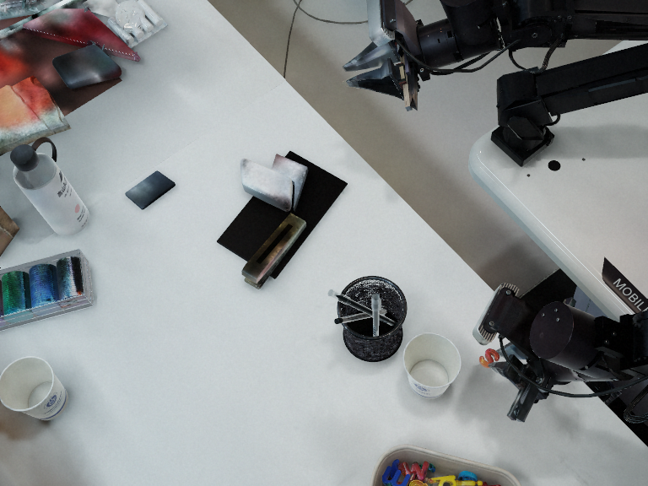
Q: Looking at this photo, what's the depth of the red pouch at (x=89, y=28)?
A: The red pouch at (x=89, y=28) has a depth from the camera of 1406 mm.
Q: how far between the stapler at (x=286, y=236) and the red pouch at (x=89, y=28)
A: Straight-line distance, the stapler at (x=286, y=236) to the red pouch at (x=89, y=28): 550 mm.
Q: If you measured straight from the paper cup at (x=34, y=391) to the point at (x=293, y=423) with a ruler, what would you get?
A: The Euclidean distance from the paper cup at (x=34, y=391) to the point at (x=293, y=423) measures 361 mm.
Q: Estimate depth: the paper cup at (x=34, y=391).
A: The distance from the camera to the paper cup at (x=34, y=391) is 1122 mm.
Q: the depth at the stapler at (x=286, y=236)?
A: Measured from the camera, the stapler at (x=286, y=236) is 1183 mm away.
